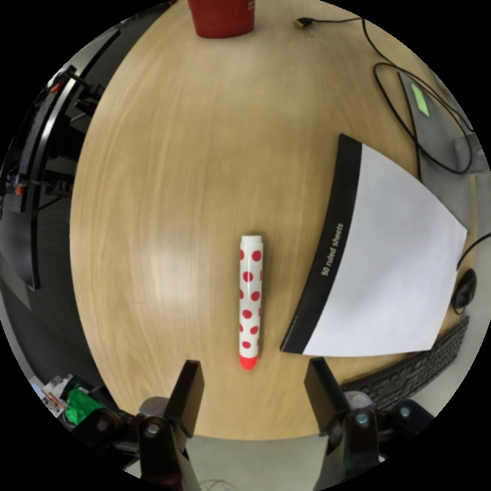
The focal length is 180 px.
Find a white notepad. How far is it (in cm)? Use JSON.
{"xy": [412, 252], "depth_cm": 13.2}
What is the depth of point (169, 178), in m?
0.135
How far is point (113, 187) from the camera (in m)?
0.135
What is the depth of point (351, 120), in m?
0.127
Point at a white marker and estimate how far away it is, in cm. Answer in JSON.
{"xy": [252, 316], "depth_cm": 12.9}
